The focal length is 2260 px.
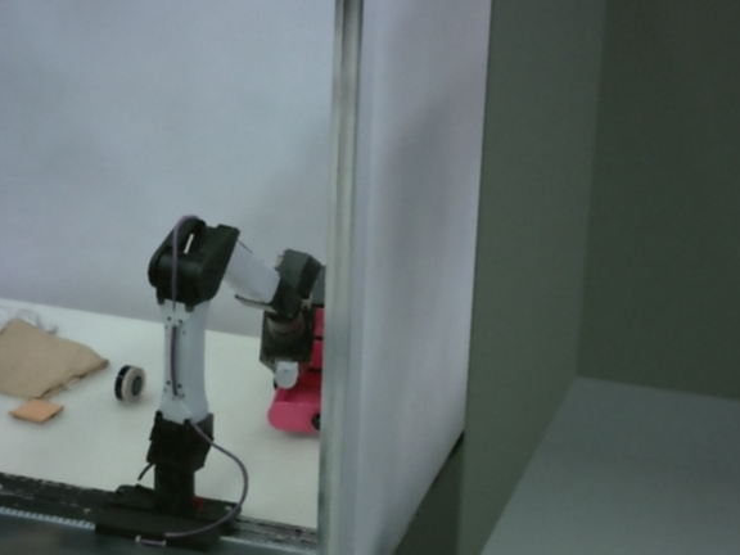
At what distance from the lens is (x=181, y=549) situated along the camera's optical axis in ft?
11.043

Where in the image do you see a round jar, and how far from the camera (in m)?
(135, 378), 3.851 m

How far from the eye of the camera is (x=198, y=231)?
3.399m

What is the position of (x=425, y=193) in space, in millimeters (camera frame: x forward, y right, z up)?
(3408, 84, 127)

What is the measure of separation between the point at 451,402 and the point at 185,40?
832 mm

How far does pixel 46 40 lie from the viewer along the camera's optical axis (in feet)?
13.610

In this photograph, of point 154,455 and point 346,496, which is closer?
point 346,496

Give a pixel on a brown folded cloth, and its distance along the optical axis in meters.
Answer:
[26,368], 3.941 meters

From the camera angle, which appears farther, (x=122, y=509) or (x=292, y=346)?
(x=292, y=346)

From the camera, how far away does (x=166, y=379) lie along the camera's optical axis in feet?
11.123

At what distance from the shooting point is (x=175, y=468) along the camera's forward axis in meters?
3.413

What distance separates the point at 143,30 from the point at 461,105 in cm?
77.5

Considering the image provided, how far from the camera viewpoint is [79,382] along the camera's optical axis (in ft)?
12.888

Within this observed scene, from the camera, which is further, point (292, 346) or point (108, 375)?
point (108, 375)

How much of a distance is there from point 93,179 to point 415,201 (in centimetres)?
105.0

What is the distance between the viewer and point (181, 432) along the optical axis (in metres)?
3.395

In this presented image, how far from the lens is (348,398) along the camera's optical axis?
3.052 meters

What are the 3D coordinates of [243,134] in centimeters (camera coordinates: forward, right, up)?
(410.1, -23.0, 26.0)

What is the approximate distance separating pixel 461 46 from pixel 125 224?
3.171 feet
